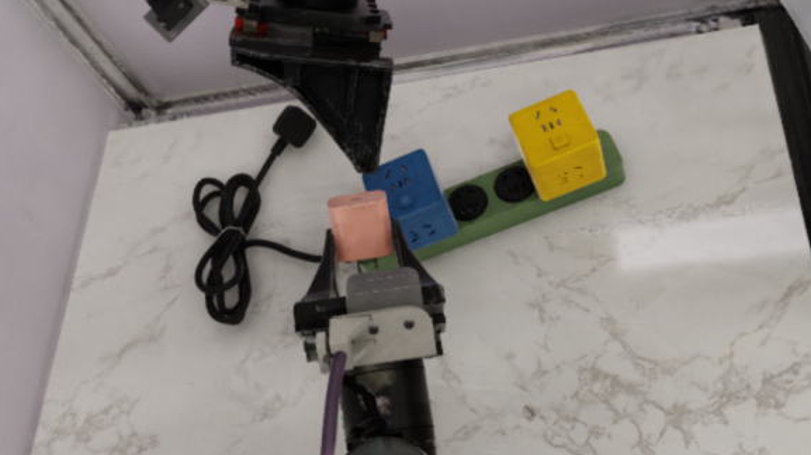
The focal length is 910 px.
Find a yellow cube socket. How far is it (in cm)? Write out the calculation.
Pixel: (546, 125)
Edge pixels: (541, 101), (577, 189)
Size in the image = sqrt((577 - 541)^2 + (189 - 101)^2) = 95 px
Physical size: about 8.2 cm
Depth = focal length * physical size / size in the image = 910 * 8.2 / 95 = 78.5 cm
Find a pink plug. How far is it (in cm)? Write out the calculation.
Pixel: (354, 231)
Edge pixels: (355, 193), (365, 259)
Size in the image = sqrt((365 - 355)^2 + (259 - 193)^2) = 67 px
Physical size: about 4.8 cm
Depth = focal length * physical size / size in the image = 910 * 4.8 / 67 = 65.2 cm
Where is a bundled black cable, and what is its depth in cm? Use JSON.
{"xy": [287, 125], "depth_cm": 92.9}
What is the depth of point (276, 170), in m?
0.948
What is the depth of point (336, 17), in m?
0.568
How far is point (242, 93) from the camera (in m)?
1.085
